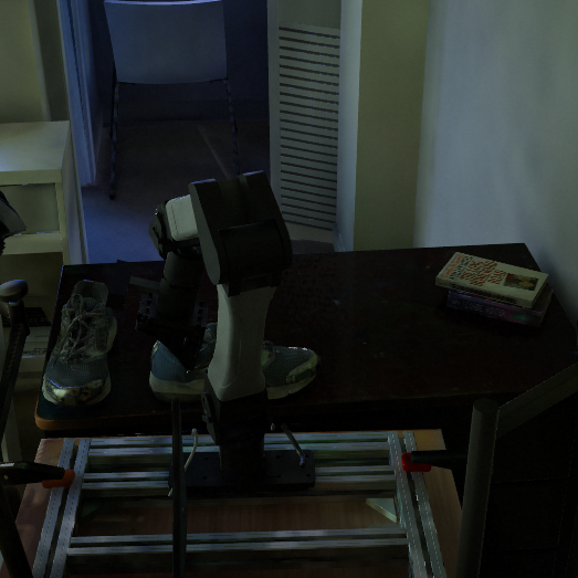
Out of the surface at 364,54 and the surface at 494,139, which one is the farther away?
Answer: the surface at 364,54
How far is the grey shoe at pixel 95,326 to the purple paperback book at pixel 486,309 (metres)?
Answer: 0.68 m
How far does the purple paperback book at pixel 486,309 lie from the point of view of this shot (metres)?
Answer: 1.80 m
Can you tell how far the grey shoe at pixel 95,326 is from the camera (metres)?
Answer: 1.61 m
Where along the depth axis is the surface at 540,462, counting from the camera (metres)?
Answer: 1.70 m
